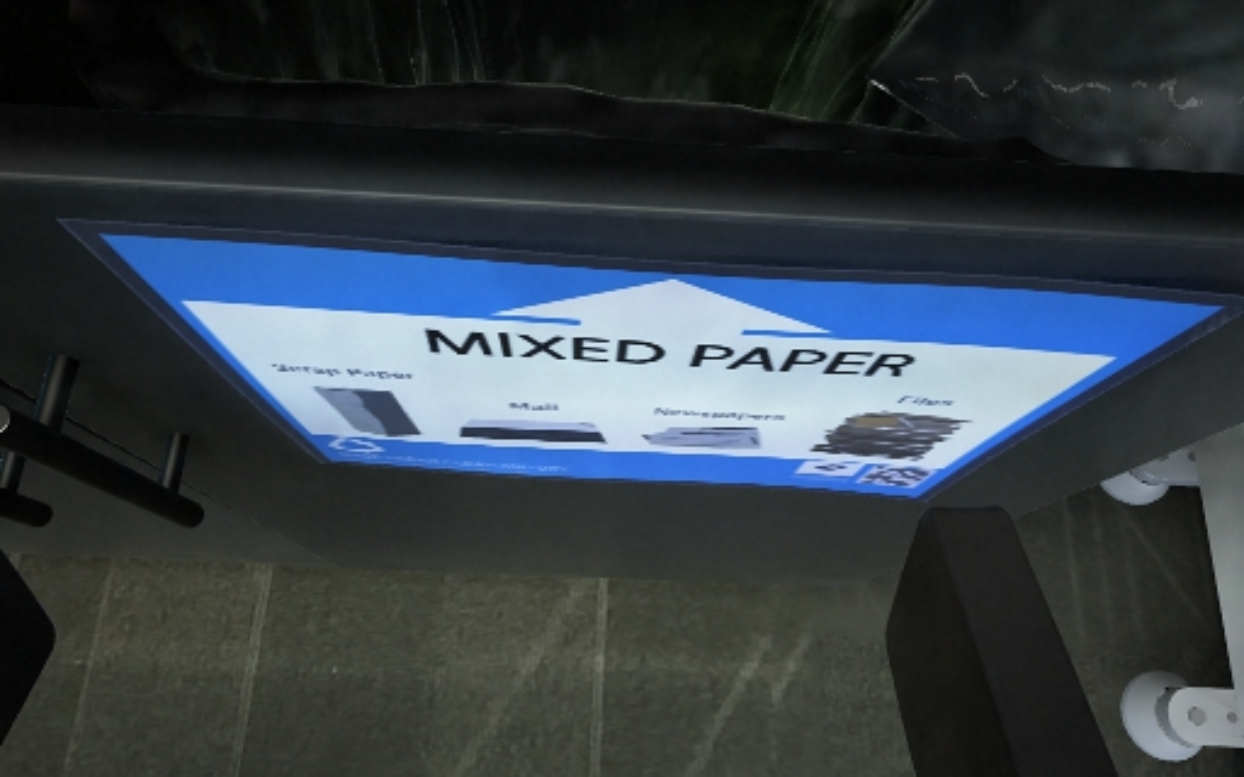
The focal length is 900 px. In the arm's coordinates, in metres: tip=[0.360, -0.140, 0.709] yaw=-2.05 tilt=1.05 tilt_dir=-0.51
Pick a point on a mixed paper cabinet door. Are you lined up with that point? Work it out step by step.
Mixed paper cabinet door: pixel (628, 290)
Going straight down, the gripper lands at: (562, 670)
Gap right in the picture ≈ 0.023 m
Gap up in the picture ≈ 0.076 m
Picture right, in the arm's axes = (cos(yaw), sin(yaw)) = (cos(-2.05), sin(-2.05)) = (-0.461, -0.887)
Picture up, in the arm's axes = (-sin(yaw), cos(yaw)) = (0.887, -0.461)
Move = gap right × picture right + gap up × picture up = 0.023 × (-0.461, -0.887) + 0.076 × (0.887, -0.461) = (0.057, -0.055) m
New position = tip + move = (0.360, -0.140) + (0.057, -0.055) = (0.417, -0.195) m
Distance to move = √(0.057² + (-0.055)²) = 0.079 m
Lined up (within 0.02 m)? 0.079 ≥ 0.02, so no
